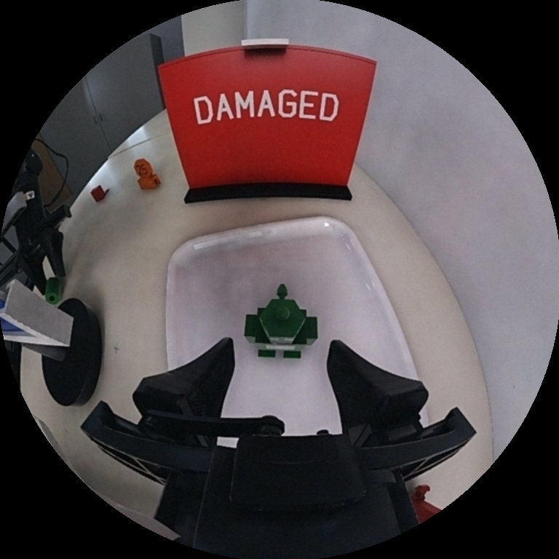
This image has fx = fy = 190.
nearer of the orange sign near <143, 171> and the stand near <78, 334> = stand
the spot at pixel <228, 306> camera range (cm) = 16
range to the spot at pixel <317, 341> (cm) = 15
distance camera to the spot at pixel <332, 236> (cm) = 20
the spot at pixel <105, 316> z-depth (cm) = 15
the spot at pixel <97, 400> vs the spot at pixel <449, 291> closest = spot at pixel <97, 400>
